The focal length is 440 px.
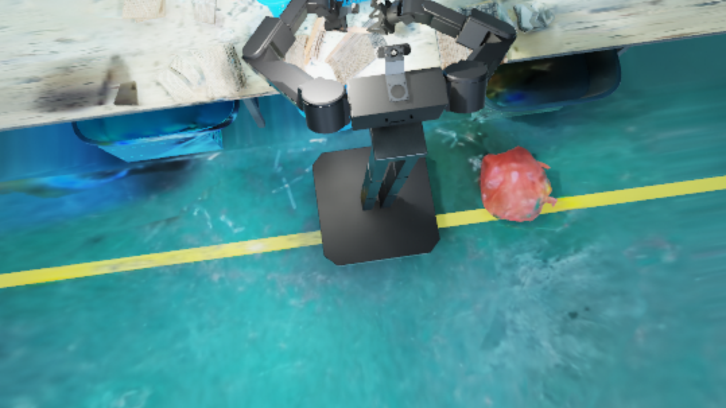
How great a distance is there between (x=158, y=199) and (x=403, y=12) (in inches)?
71.02

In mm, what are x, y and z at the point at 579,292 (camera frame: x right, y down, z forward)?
(1212, 497, 2529)

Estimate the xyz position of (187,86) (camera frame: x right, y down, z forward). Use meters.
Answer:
(-0.686, -0.458, 1.677)

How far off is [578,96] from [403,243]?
3.997 ft

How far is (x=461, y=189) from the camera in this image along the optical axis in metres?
2.597

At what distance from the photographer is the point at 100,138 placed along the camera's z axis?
85.54 inches

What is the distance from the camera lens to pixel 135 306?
7.919 ft

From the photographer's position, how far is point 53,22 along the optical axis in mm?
1699

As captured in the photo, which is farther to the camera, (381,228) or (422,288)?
(422,288)

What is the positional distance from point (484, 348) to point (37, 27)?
8.512 ft

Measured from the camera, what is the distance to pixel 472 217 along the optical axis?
257.2 centimetres

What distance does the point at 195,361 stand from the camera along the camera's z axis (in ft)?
7.814

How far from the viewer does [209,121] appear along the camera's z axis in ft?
7.447

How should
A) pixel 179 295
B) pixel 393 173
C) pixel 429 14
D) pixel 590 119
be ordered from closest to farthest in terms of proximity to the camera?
1. pixel 429 14
2. pixel 393 173
3. pixel 179 295
4. pixel 590 119

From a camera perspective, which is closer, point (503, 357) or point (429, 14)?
point (429, 14)

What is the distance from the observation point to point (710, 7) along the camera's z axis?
5.963 feet

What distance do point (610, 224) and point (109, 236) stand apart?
2889mm
